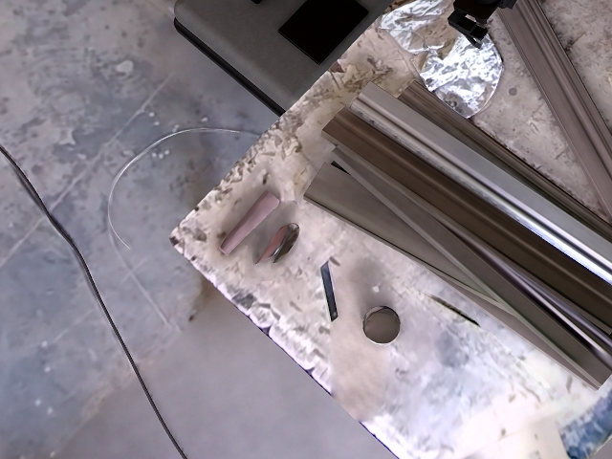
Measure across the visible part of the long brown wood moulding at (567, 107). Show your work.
True size ≈ 7.4 cm
Opposite edges: (553, 115), (589, 96)
Size in pixels = √((589 - 553)² + (115 - 96)²) = 41 px
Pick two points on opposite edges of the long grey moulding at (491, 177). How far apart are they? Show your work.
True size ≈ 6.0 cm
Opposite edges: (480, 195), (499, 167)
Size in pixels = √((499 - 480)² + (195 - 167)²) = 34 px
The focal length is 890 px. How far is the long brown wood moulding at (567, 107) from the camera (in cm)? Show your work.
Depth = focal length × true size / size in pixels = 890 × 7.4 / 41 = 160.6 cm
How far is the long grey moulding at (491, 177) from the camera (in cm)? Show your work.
Depth = focal length × true size / size in pixels = 890 × 6.0 / 34 = 157.1 cm
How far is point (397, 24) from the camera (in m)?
1.664
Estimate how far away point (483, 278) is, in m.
1.476
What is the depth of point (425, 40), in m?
1.647
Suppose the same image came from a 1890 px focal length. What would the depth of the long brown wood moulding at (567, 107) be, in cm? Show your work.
Depth = focal length × true size / size in pixels = 1890 × 7.4 / 41 = 341.1 cm
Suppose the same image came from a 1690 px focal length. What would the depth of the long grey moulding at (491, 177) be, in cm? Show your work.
Depth = focal length × true size / size in pixels = 1690 × 6.0 / 34 = 298.2 cm
